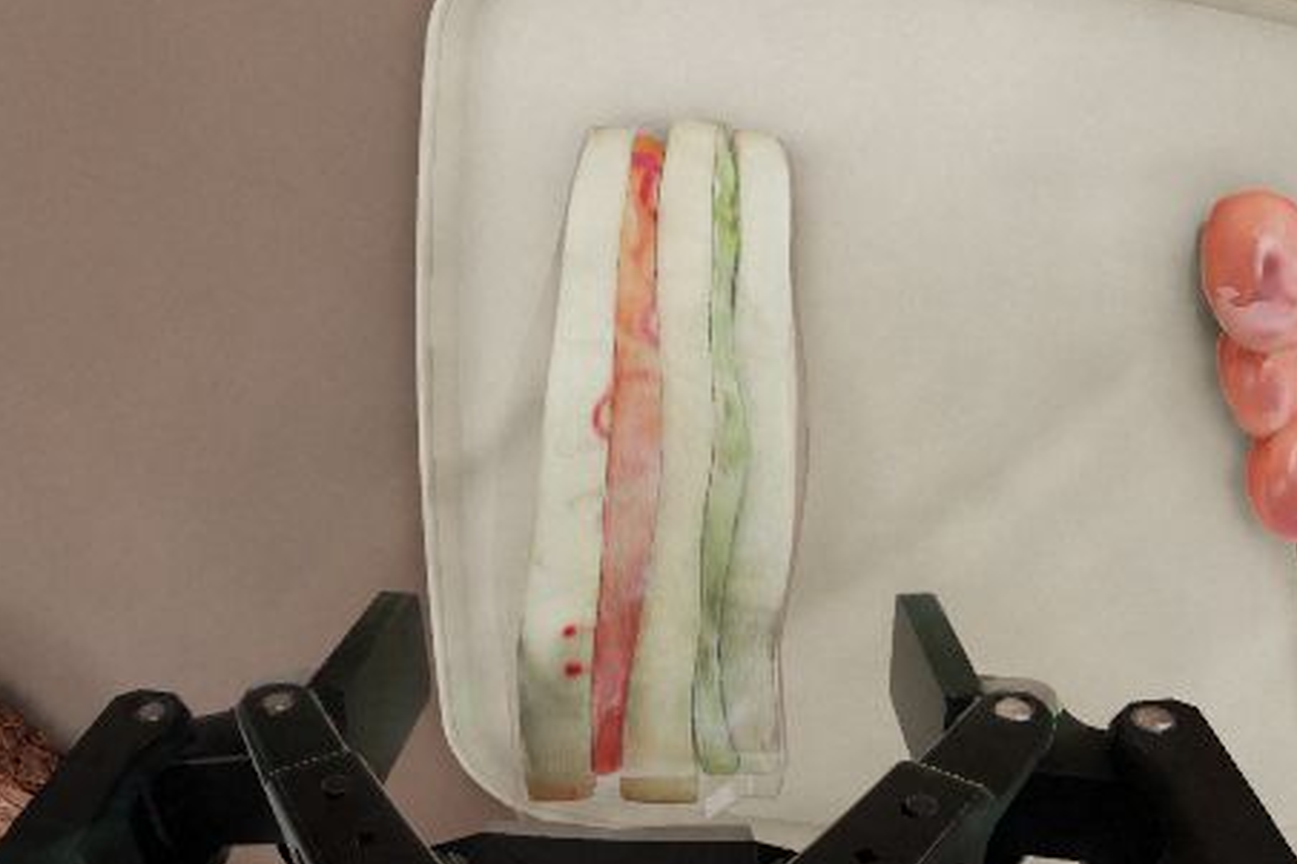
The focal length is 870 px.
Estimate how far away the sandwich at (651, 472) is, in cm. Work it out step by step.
Actual size ≈ 5.7 cm
Edges: (499, 463), (806, 483)
Size in pixels = √((806 - 499)² + (483 - 463)²) = 308 px
Depth = focal length × actual size / size in pixels = 870 × 5.7 / 308 = 16.1 cm
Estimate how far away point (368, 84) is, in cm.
22.0
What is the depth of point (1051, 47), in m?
0.196
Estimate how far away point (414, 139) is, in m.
0.222
